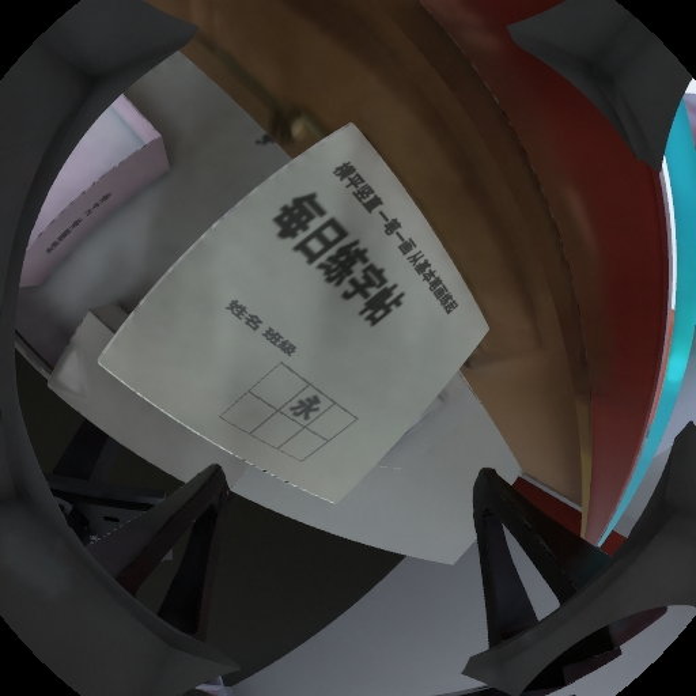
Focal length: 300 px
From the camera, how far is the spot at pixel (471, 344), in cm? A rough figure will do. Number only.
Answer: 23
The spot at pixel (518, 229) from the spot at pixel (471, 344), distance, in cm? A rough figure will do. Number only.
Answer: 10
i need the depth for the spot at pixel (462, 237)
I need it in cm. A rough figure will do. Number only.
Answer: 19
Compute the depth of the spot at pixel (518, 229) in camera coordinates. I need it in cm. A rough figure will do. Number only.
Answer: 15
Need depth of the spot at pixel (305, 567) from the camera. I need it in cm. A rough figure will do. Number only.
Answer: 128
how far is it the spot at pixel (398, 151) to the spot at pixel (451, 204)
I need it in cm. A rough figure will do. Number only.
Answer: 5
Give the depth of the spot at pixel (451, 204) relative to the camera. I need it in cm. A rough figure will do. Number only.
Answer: 17
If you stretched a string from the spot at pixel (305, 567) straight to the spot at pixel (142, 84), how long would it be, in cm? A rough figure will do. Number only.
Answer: 179
